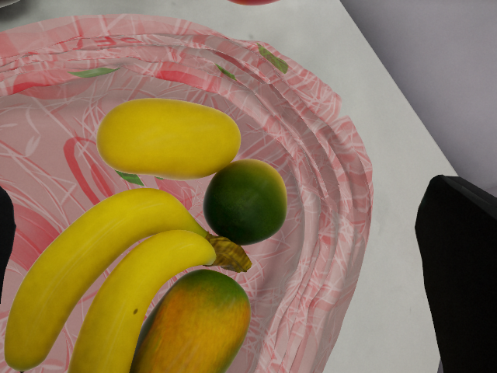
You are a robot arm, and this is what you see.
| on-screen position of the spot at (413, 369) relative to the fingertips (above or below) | Below. |
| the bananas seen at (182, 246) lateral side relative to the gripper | Left. |
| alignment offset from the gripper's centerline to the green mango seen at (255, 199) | Right: 1.2 cm and down: 9.2 cm. |
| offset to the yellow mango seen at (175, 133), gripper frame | Left: 4.9 cm, down: 3.5 cm and forward: 20.5 cm. |
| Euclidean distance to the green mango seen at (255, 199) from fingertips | 22.9 cm. |
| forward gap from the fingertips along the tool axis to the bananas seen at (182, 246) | 15.8 cm. |
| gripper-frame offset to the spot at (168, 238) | Left: 5.0 cm, down: 9.9 cm and forward: 16.0 cm. |
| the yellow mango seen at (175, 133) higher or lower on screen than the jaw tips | Higher. |
